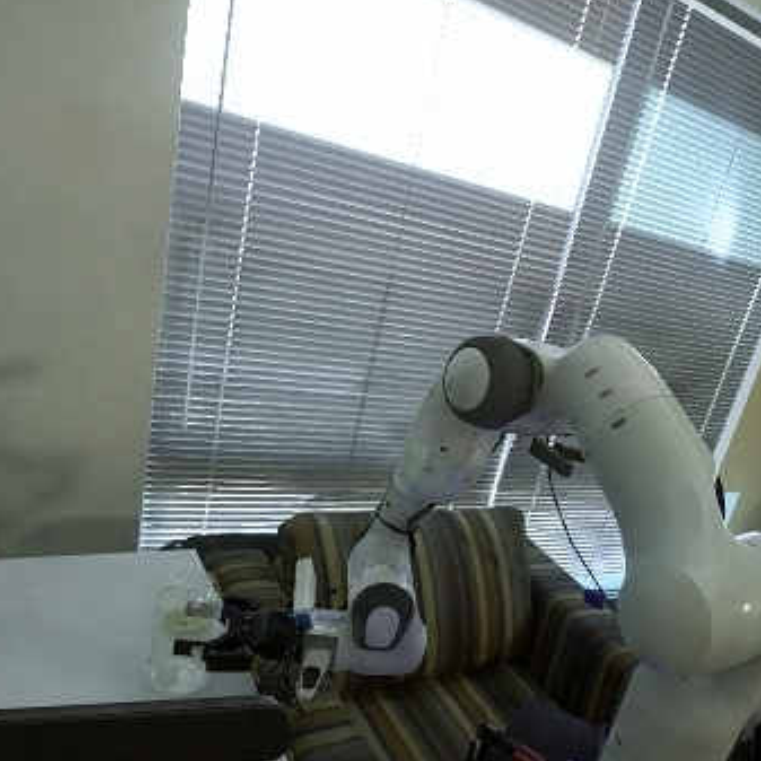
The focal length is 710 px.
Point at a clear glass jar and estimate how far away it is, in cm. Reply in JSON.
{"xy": [195, 597], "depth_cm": 94.4}
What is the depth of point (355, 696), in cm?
139.8
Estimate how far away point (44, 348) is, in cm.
142.3
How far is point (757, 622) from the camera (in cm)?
57.5
